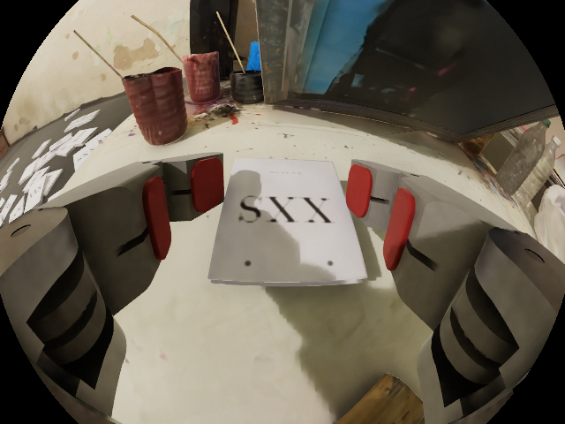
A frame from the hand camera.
| shallower of the dusty pink cup near (197, 73) and the spot at pixel (380, 225) | the spot at pixel (380, 225) |
| line length the dark red cup near (166, 101) to the dusty pink cup near (197, 73) | 0.139 meters |
| depth reading for the clear plastic bottle near (506, 173) | 0.253 meters |
| the white printed card near (262, 205) z-depth | 0.136 meters |
| straight-line distance the clear plastic bottle near (506, 173) to the white printed card near (262, 205) | 0.550 meters |
| depth excess of the dark red cup near (166, 101) over the spot at pixel (417, 64) | 0.053 meters |
| excess range of the spot at pixel (278, 195) relative to the spot at pixel (403, 200) | 0.079 meters |
| depth of the spot at pixel (255, 52) | 0.337 meters |
